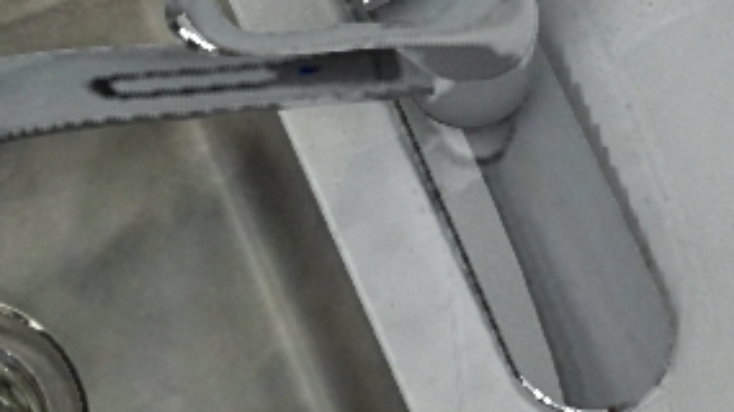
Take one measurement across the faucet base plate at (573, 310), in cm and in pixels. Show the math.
Real size ≈ 5.7 cm
Opposite edges: (466, 275), (617, 206)
Apparent size = √((617 - 466)² + (275 - 206)²) = 166 px
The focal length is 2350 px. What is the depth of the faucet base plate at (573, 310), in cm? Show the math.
Depth = focal length · real size / apparent size = 2350 · 5.7 / 166 = 80.7 cm
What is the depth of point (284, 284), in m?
0.956
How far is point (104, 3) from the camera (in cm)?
101.9
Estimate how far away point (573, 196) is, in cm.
79.7
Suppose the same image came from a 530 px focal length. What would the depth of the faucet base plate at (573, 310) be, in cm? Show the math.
Depth = focal length · real size / apparent size = 530 · 5.7 / 166 = 18.2 cm
